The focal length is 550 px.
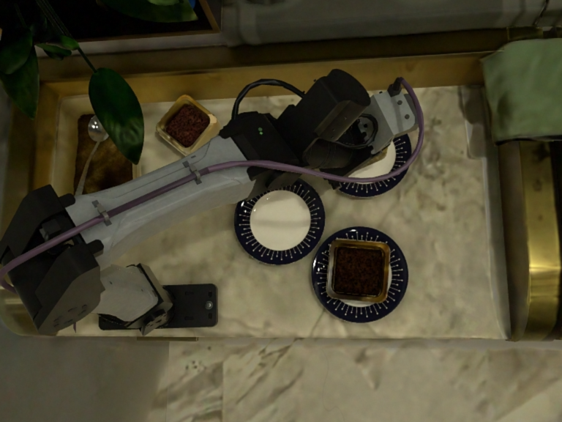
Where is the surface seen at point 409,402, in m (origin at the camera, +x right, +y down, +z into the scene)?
(0.361, 0.538, 1.544)

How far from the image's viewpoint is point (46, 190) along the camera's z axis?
48.5cm

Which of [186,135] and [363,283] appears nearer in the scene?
[363,283]

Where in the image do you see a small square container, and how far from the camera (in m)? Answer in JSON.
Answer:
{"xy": [356, 273], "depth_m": 0.843}

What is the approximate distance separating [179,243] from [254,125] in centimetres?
40.4

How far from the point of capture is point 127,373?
1374 mm

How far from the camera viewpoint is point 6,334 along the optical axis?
0.909 metres

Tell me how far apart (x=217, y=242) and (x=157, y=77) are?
0.940 ft

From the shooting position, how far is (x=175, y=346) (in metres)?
1.671

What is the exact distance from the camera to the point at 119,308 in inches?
27.37

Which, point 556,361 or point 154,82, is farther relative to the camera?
point 556,361

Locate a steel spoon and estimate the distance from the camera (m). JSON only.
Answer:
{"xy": [97, 136], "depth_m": 0.989}

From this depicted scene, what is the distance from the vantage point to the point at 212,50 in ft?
2.842

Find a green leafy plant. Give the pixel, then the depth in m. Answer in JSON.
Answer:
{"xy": [105, 104], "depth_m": 0.539}

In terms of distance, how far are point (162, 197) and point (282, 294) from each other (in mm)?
419

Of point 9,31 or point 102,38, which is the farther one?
point 102,38

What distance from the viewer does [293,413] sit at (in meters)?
1.583

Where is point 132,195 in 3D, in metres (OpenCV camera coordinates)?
(-0.137, -0.015, 0.509)

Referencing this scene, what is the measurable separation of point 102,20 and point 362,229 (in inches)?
20.22

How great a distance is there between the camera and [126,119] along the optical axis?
552 millimetres
